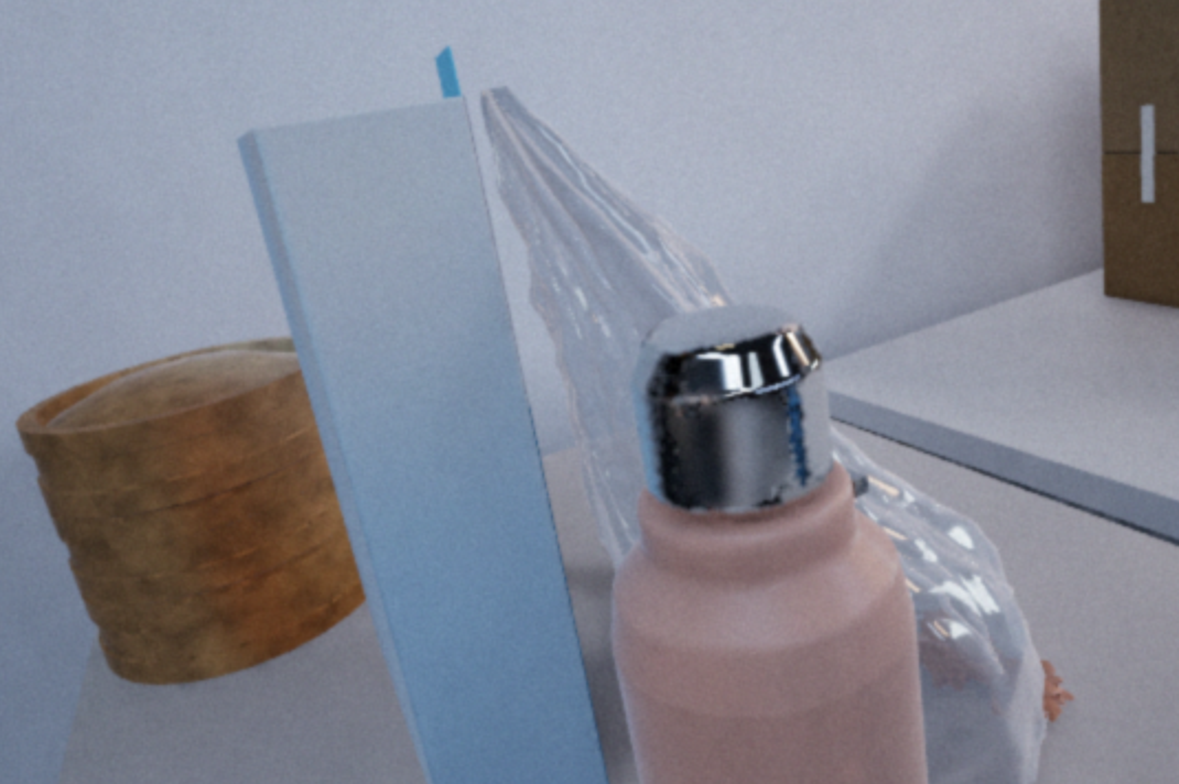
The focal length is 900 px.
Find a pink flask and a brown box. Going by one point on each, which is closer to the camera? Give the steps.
Pink flask: at (759, 688), depth ≈ 21.0 cm
Brown box: at (1160, 249), depth ≈ 82.5 cm
Compare the depths: 21.0 < 82.5
Closer to the camera: pink flask
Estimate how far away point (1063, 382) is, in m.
0.700
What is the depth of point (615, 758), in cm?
37.8
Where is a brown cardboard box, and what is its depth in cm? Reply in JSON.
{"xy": [1171, 69], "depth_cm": 77.1}
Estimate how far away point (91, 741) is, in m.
0.445
